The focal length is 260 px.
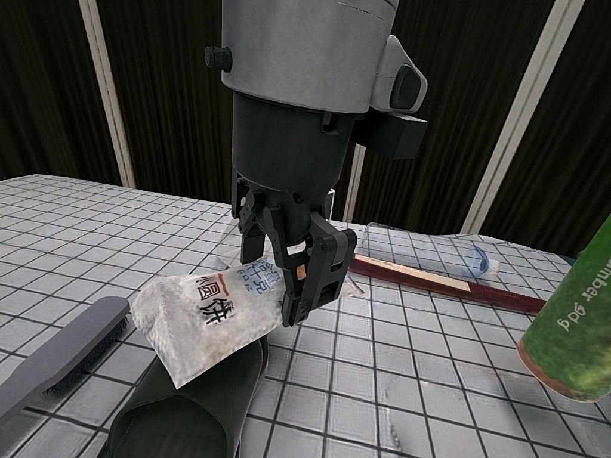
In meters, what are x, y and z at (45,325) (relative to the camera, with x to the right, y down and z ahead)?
(-0.305, 0.113, 0.304)

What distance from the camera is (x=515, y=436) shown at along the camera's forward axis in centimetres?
24.7

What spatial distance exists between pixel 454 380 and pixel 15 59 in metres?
1.329

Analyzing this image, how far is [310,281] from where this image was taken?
164 mm

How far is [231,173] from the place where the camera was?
3.251ft

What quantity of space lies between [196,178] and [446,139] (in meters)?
0.929

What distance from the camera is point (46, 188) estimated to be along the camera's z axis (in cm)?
64.2

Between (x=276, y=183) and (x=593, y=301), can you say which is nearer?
(x=276, y=183)

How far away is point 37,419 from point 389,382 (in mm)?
327

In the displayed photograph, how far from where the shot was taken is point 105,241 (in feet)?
1.524

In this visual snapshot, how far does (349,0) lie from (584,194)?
911 millimetres

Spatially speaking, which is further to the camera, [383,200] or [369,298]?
[383,200]

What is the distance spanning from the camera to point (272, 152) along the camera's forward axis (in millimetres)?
141

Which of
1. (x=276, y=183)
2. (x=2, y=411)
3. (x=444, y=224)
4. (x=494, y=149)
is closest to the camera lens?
(x=276, y=183)

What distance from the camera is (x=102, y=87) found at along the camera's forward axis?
0.929 metres

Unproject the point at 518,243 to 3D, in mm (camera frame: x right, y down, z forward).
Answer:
(660, 43, 806)

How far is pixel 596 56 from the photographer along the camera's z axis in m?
0.604

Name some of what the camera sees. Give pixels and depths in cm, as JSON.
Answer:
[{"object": "white snack bag", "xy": [187, 305], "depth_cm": 18.9}, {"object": "grey brush", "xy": [52, 354], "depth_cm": 23.4}, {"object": "folding fan", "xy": [381, 269], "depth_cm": 42.9}, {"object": "clear plastic bottle", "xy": [473, 265], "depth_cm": 43.3}]
